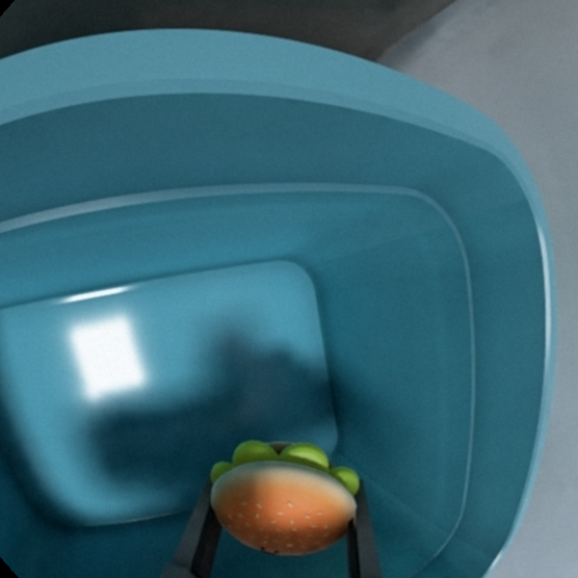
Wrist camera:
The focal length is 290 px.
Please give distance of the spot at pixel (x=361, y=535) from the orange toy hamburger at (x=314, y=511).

2.0 centimeters

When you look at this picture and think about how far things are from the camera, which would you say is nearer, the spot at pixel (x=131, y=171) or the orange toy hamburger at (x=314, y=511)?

the spot at pixel (x=131, y=171)

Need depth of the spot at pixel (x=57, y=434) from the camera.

12.2 centimeters

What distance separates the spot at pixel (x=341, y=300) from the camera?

16.4 centimeters

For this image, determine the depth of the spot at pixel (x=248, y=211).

7.2 centimeters

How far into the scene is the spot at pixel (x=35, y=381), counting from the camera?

11.9 centimeters

